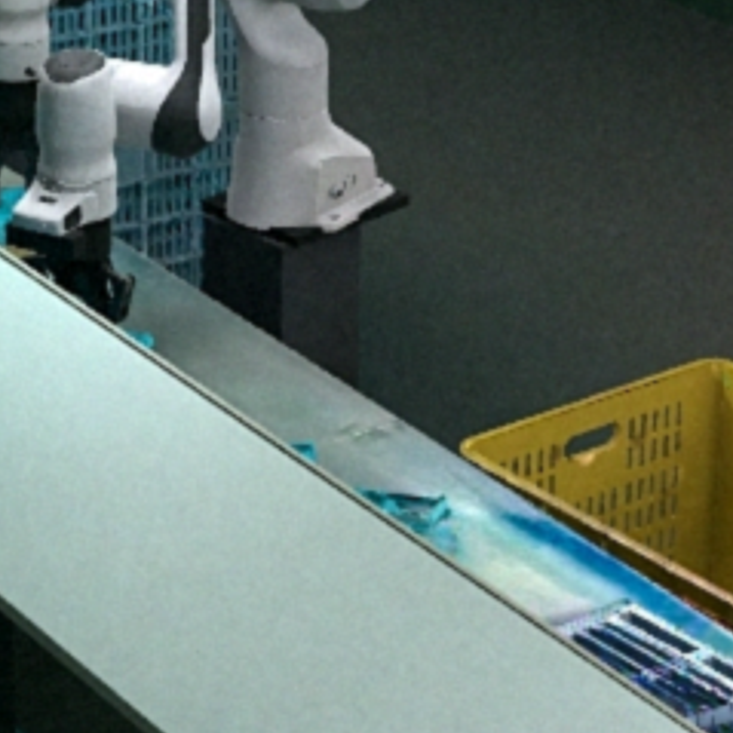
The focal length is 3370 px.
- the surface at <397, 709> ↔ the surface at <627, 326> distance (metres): 3.33
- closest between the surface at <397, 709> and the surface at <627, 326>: surface at <397, 709>
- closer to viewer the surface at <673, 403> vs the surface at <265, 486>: surface at <265, 486>
